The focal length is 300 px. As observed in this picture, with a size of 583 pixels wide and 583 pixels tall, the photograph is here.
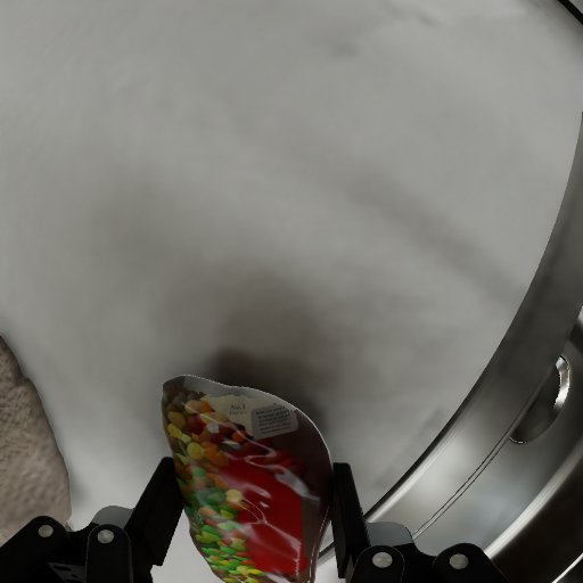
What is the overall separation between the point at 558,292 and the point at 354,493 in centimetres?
12.1

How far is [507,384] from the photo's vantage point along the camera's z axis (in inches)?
4.10

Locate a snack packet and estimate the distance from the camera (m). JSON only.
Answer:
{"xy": [259, 505], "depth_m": 0.082}

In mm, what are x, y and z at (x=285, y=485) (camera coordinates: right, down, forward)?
(-2, 60, 81)

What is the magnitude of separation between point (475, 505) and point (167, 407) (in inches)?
15.26

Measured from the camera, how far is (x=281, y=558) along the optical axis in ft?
0.28

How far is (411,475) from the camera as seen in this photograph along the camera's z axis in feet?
0.36

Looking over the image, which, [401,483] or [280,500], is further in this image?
[401,483]

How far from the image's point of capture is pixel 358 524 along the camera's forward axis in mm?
64

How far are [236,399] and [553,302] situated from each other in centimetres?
13.8

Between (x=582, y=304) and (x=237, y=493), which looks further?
(x=582, y=304)

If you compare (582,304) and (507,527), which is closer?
(582,304)

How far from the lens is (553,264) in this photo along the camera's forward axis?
0.10m

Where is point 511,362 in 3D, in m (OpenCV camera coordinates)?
(0.094, 0.030, 0.103)

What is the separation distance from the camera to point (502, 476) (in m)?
0.25

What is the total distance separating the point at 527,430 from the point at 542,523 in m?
0.18

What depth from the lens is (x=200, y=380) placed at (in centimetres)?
8.5

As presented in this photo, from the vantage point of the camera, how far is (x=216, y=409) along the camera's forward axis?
0.08 m
